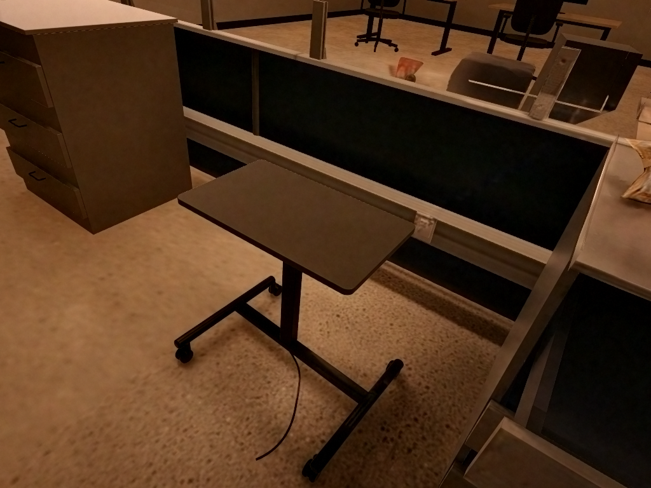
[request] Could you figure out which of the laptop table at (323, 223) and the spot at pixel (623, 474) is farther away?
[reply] the laptop table at (323, 223)
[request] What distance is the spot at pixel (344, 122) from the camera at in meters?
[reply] 1.62 metres
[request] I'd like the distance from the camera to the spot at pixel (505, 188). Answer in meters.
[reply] 1.37 metres
